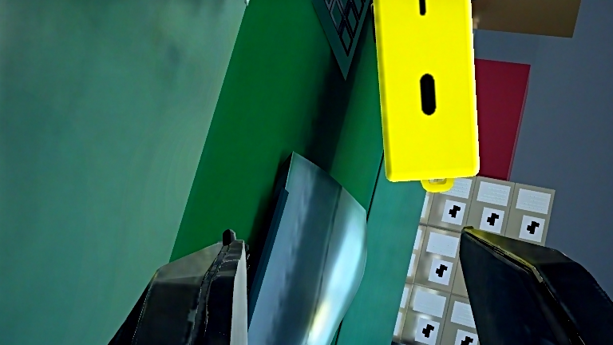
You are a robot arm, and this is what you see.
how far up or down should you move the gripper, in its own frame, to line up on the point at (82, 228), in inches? 3.1 down
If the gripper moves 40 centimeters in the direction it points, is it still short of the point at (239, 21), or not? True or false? false
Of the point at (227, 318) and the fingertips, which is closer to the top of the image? the fingertips
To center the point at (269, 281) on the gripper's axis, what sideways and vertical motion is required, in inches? 1.0 left, 8.3 down
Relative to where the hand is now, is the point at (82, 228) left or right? left
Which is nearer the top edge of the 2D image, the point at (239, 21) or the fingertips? the point at (239, 21)
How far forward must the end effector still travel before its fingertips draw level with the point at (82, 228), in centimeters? 13.8
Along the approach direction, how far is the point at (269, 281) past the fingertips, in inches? 10.7
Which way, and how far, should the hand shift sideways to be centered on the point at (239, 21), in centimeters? 3.9 left
